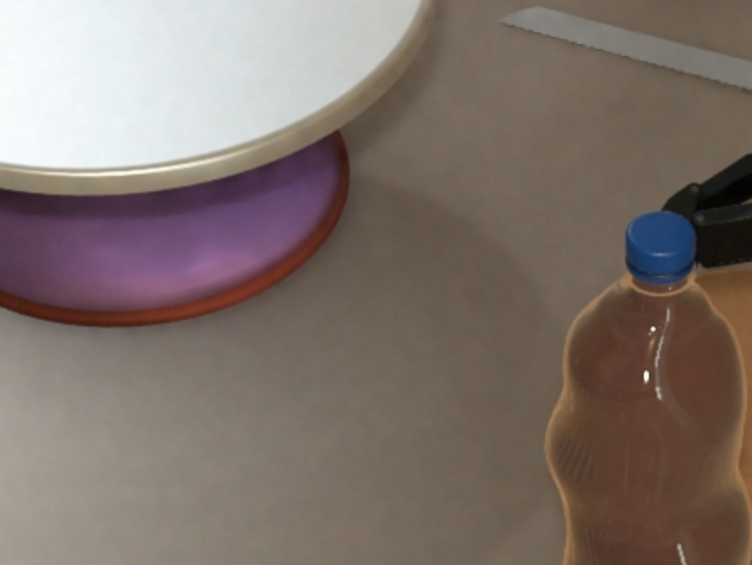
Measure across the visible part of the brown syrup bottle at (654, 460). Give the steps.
Real size ≈ 7.7 cm
Opposite edges: (549, 466), (738, 457)
Apparent size = √((738 - 549)² + (466 - 457)²) = 189 px
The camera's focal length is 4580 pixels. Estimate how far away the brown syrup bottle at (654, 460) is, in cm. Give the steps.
Depth = focal length · real size / apparent size = 4580 · 7.7 / 189 = 186.6 cm
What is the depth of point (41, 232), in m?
2.21
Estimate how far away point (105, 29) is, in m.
2.15
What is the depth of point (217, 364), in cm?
216.9
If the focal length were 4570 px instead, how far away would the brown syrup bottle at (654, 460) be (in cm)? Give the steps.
Depth = focal length · real size / apparent size = 4570 · 7.7 / 189 = 186.2 cm
